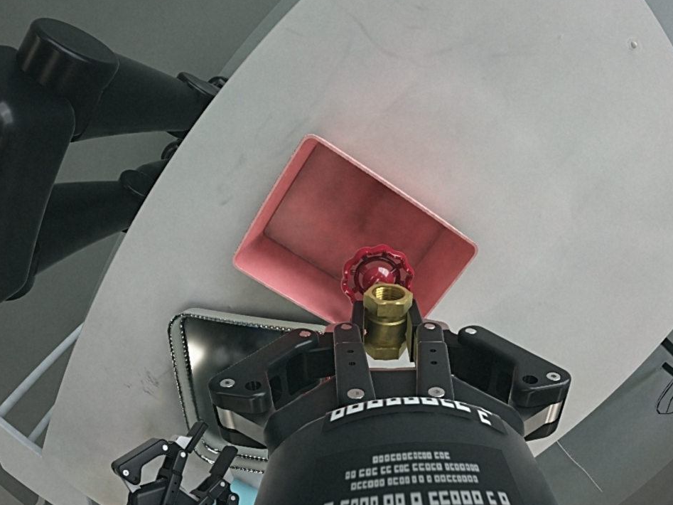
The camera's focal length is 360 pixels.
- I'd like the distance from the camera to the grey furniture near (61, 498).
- About 61.4 cm.
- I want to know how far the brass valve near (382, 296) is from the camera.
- About 19.9 cm.
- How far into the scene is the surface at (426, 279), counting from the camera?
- About 27.8 cm.
